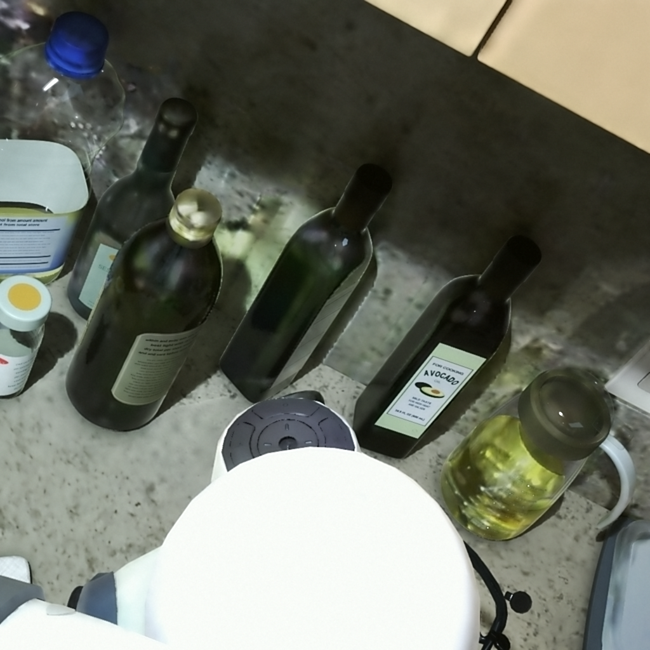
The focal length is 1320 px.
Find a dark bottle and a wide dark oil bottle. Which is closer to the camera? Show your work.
Dark bottle: pixel (441, 364), depth ~ 106.1 cm
Wide dark oil bottle: pixel (165, 324), depth ~ 96.3 cm
Depths: 96.3 < 106.1
Answer: wide dark oil bottle
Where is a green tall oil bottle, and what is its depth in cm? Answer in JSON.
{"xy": [316, 249], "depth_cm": 100.9}
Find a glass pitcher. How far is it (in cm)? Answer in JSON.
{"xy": [575, 412], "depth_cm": 104.5}
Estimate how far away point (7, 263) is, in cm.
108.7
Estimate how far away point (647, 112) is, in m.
0.565
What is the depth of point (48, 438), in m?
1.058
